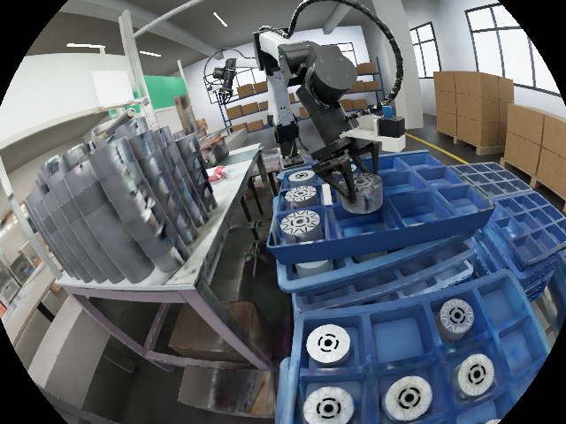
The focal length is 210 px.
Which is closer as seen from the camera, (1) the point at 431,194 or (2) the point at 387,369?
(2) the point at 387,369

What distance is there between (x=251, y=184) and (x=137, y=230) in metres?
1.558

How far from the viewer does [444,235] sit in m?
0.315

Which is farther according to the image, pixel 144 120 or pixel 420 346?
pixel 144 120

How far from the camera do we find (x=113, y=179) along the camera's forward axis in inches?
9.19

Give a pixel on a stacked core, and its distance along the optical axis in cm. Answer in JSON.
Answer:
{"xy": [101, 221], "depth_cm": 25.6}

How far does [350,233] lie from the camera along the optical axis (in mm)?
382

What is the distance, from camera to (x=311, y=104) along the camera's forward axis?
0.289 m

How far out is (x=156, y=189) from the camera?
33.0cm

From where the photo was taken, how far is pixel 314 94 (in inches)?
9.42

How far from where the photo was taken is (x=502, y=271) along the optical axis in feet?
0.851

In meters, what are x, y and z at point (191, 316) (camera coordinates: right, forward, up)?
(-0.400, 0.769, -0.458)

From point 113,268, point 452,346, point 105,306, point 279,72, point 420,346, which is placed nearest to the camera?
point 452,346

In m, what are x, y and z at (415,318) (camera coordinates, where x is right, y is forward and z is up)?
(0.260, 0.315, -0.210)

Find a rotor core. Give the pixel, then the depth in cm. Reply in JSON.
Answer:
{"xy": [366, 182], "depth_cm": 32.5}

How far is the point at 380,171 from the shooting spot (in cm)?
57.4

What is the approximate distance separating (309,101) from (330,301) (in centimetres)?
39.9

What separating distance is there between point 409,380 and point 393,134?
1.171 ft

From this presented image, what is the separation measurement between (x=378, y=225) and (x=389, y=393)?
30.5 cm

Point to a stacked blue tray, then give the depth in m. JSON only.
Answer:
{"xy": [308, 279], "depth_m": 0.343}
